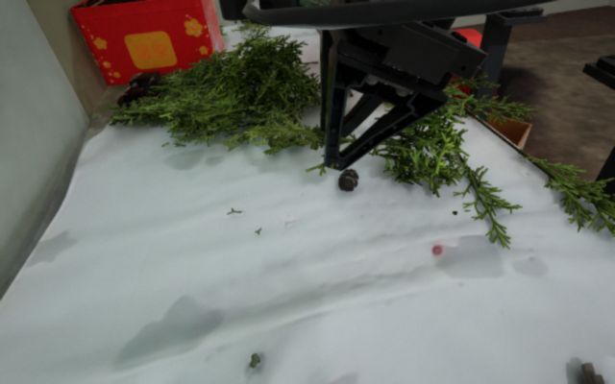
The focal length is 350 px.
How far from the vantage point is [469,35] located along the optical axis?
1.591 m

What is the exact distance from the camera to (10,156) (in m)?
0.327

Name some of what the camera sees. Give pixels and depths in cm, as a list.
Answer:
- bushy green sprig (435, 124): 29.6 cm
- branch (599, 203): 25.7 cm

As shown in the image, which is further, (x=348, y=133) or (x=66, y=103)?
(x=66, y=103)

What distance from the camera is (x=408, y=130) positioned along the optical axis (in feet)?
1.010

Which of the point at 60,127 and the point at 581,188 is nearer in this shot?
the point at 581,188

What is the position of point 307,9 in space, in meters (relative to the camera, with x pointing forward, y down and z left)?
(0.095, -0.050, 0.000)

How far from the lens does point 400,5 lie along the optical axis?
7.8 cm

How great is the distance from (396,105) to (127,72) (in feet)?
1.715

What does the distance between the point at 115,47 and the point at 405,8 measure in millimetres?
591

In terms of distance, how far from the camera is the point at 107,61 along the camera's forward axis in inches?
21.71

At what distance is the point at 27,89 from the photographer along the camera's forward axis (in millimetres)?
370

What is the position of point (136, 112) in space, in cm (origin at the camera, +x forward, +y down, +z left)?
(42.4, -9.7, 20.8)

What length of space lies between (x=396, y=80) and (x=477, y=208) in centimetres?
15.7

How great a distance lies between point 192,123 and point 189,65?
0.226m

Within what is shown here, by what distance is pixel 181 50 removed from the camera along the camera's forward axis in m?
0.553

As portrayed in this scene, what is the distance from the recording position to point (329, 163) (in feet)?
0.767

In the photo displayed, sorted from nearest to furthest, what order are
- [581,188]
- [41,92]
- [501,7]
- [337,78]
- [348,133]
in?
[501,7], [337,78], [348,133], [581,188], [41,92]
